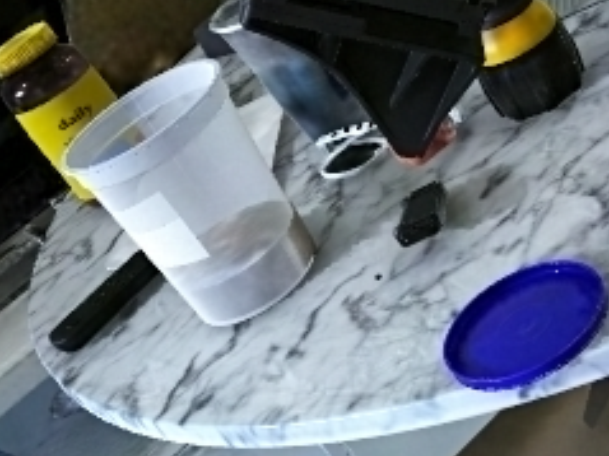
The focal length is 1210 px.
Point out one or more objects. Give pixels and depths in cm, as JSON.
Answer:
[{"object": "blue lid", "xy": [551, 312], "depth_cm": 58.9}, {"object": "translucent plastic tub", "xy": [245, 250], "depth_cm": 74.5}, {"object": "black remote", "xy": [126, 278], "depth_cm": 89.2}]

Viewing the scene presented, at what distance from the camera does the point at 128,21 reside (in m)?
1.539

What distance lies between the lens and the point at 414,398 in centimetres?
60.0

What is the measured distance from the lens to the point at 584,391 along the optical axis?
1.708m

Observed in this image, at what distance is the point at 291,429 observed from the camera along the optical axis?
2.119ft

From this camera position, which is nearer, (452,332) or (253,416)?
(452,332)

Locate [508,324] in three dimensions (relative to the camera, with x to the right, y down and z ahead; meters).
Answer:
(0.102, 0.048, 0.600)

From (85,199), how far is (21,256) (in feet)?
1.713

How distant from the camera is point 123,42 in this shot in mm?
1539

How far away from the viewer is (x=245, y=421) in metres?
0.670

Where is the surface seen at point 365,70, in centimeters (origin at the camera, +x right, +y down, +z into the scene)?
(2.6, -6.7, 51.4)

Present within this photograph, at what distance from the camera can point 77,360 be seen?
2.821ft

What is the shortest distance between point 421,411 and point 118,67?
102.8cm

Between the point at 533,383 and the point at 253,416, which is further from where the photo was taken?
the point at 253,416

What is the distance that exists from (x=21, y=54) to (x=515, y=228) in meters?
0.527

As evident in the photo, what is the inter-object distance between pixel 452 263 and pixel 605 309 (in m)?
0.134

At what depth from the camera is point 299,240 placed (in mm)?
773

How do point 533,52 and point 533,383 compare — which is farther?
point 533,52
